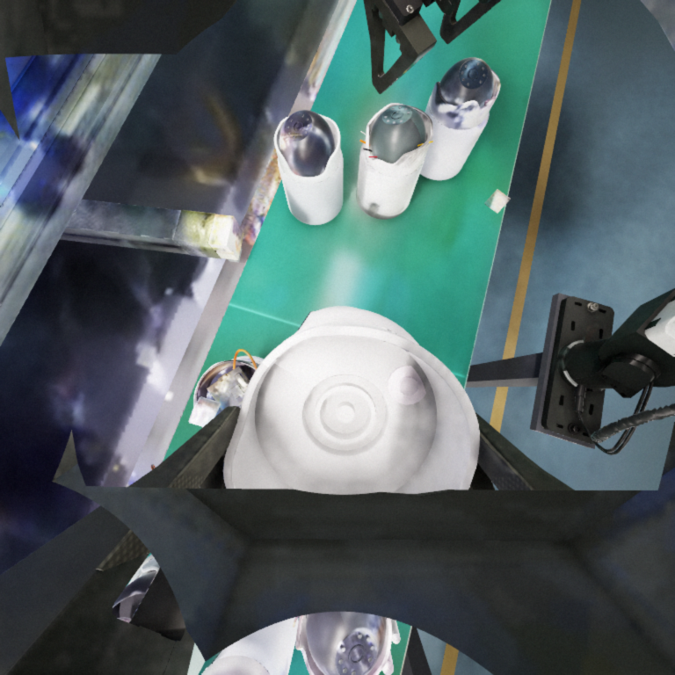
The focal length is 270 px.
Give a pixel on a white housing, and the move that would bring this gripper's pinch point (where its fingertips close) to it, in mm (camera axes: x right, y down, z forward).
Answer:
[395, 194], offset (81, -241, 284)

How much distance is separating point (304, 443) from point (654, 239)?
195.6 centimetres

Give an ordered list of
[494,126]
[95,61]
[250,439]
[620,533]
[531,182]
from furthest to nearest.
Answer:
[531,182]
[494,126]
[95,61]
[250,439]
[620,533]

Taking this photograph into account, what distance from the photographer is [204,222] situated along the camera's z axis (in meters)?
0.365

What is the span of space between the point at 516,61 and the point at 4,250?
815 mm

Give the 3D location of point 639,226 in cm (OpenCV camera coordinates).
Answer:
(143.8, -53.0, 126.9)

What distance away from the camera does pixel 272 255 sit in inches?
17.15

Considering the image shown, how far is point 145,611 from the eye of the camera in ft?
0.245

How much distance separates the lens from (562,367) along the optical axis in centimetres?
36.6

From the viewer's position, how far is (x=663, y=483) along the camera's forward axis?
14 mm

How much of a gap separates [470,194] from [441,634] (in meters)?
0.559

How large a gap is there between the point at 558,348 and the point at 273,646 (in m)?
0.495

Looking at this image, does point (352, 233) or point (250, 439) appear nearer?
point (250, 439)

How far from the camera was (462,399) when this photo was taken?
8.1 centimetres

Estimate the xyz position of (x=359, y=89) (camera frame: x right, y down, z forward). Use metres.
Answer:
(0.040, -0.467, 0.501)

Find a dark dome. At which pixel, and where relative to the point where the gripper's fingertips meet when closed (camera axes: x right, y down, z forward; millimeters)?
(472, 79), offset (167, -356, 229)

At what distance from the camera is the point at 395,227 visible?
44.4 centimetres

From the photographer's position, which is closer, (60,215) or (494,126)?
(60,215)

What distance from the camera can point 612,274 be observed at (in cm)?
122.2
